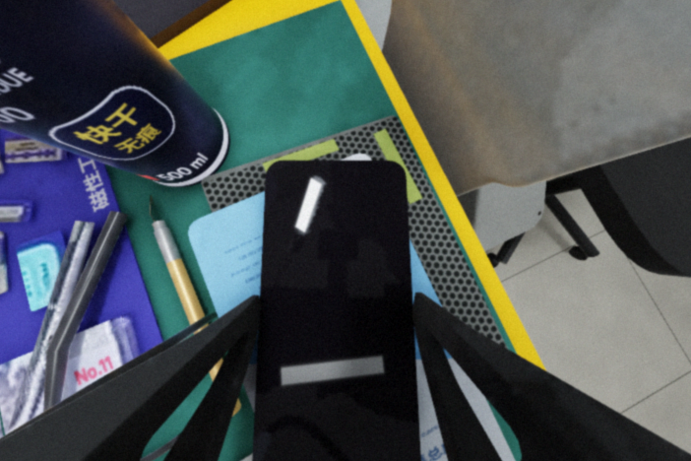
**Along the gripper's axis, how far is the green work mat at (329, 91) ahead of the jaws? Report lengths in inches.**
4.1 in along the approach axis.

